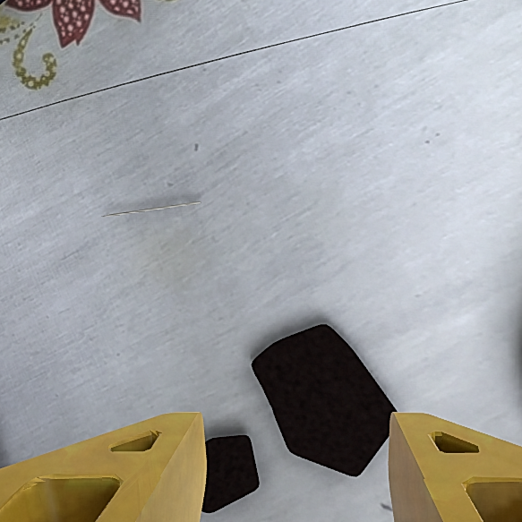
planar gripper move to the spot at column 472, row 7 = 5 cm right / 5 cm up.
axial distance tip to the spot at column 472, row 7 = 12 cm.
